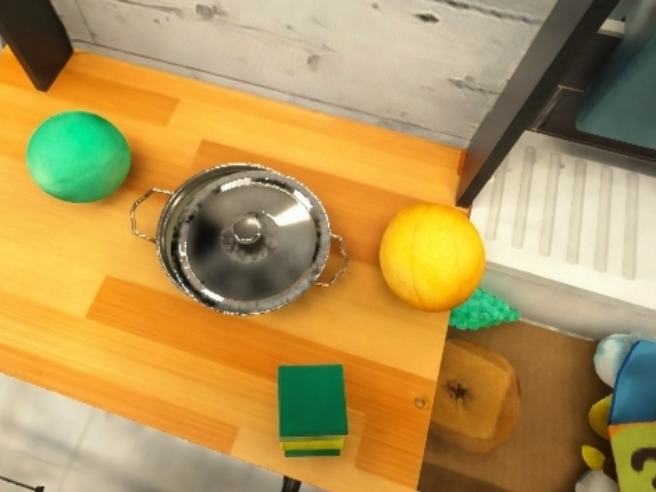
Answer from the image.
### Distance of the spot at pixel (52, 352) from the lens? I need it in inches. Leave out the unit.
11.3

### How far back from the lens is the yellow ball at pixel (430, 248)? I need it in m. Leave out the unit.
0.272

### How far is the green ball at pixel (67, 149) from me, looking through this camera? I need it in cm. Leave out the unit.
27.4

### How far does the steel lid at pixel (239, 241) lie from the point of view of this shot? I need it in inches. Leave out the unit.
10.9

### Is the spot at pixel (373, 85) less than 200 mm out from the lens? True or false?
False

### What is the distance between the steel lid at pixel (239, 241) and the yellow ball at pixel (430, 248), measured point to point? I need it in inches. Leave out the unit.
4.3

